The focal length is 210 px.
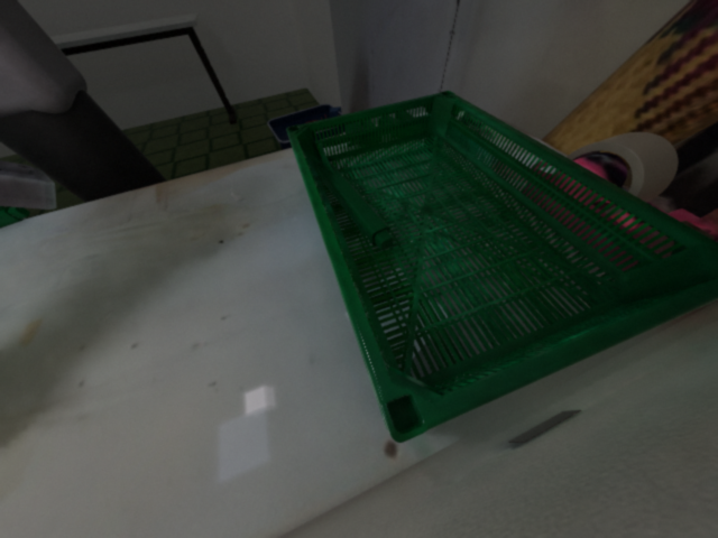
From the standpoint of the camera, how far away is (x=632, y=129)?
0.306 m

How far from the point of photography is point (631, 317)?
5.39 inches

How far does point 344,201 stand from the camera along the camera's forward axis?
27.3 centimetres

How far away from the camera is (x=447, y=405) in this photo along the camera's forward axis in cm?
11.8

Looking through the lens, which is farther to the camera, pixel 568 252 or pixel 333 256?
pixel 568 252

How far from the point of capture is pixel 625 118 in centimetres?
30.6

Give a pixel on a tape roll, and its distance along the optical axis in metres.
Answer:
(659, 172), 0.208 metres

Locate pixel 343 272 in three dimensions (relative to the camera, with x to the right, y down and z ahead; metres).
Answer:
(-0.012, 0.003, 0.172)

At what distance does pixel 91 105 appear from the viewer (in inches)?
16.83

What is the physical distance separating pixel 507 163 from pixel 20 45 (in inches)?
29.81

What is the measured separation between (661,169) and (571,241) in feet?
0.303

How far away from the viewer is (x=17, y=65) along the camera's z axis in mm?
329

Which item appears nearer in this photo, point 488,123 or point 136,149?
point 488,123

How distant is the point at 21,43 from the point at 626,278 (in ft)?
2.857

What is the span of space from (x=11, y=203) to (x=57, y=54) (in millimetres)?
505

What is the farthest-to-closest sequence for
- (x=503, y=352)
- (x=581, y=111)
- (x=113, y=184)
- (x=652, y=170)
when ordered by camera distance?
(x=113, y=184) → (x=581, y=111) → (x=652, y=170) → (x=503, y=352)

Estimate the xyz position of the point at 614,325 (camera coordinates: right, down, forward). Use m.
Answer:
(0.162, 0.036, 0.135)

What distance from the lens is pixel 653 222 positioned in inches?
7.27
